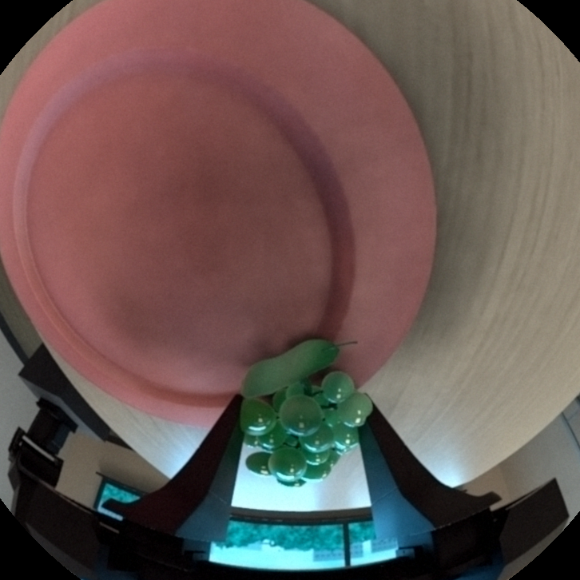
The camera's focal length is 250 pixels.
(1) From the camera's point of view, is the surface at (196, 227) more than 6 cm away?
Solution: Yes.
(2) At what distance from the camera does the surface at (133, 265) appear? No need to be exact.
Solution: 9 cm.
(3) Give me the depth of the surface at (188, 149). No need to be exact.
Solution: 7 cm.
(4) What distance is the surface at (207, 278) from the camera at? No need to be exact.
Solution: 10 cm.
